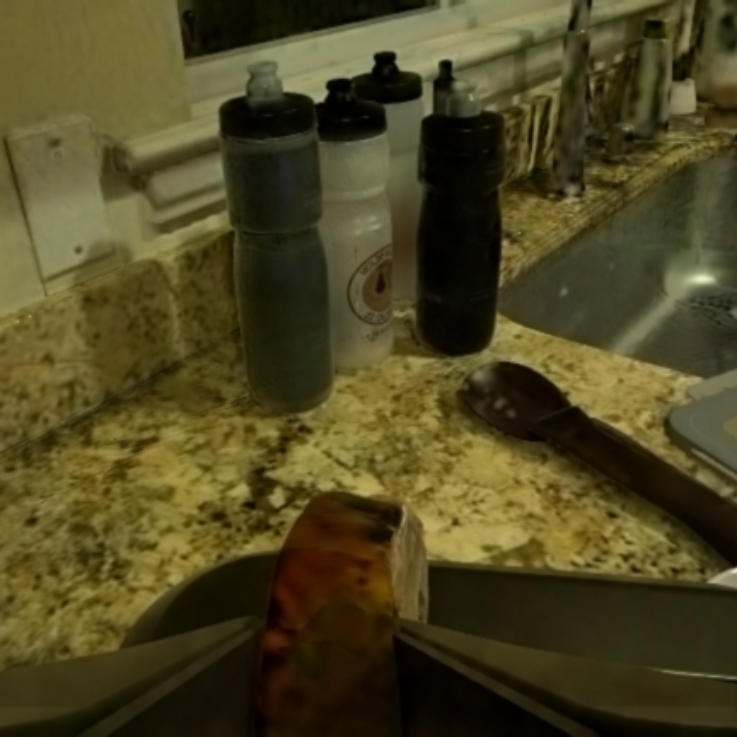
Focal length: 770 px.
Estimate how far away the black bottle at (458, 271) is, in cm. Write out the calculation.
Physical size ≈ 17.7 cm
Opposite edges: (456, 356), (461, 152)
Size in pixels = sqrt((461 - 456)^2 + (356 - 152)^2) = 204 px
Depth = focal length * physical size / size in pixels = 770 * 17.7 / 204 = 66.8 cm
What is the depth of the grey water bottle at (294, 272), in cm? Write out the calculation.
Physical size ≈ 6.8 cm
Opposite edges: (235, 278), (327, 270)
Size in pixels = sqrt((327 - 235)^2 + (278 - 270)^2) = 92 px
Depth = focal length * physical size / size in pixels = 770 * 6.8 / 92 = 56.9 cm
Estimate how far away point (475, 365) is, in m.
0.67
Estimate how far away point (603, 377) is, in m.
0.64
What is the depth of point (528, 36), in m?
1.00
